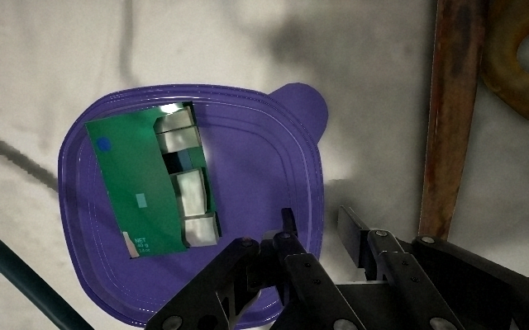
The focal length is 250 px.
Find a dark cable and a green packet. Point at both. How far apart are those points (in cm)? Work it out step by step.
Dark cable: at (55, 304), depth ≈ 12.0 cm
Green packet: at (173, 196), depth ≈ 14.4 cm
Gap across the image ≈ 6.9 cm
Depth gap = 14.4 − 12.0 = 2.4 cm
Total distance = √(gap across the image² + depth gap²) = √(6.9² + 2.4²) = 7.3 cm
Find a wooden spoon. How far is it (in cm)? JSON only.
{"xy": [442, 156], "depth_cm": 14.8}
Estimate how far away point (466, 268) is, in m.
0.095
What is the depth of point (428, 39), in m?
0.145
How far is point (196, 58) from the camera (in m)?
0.148
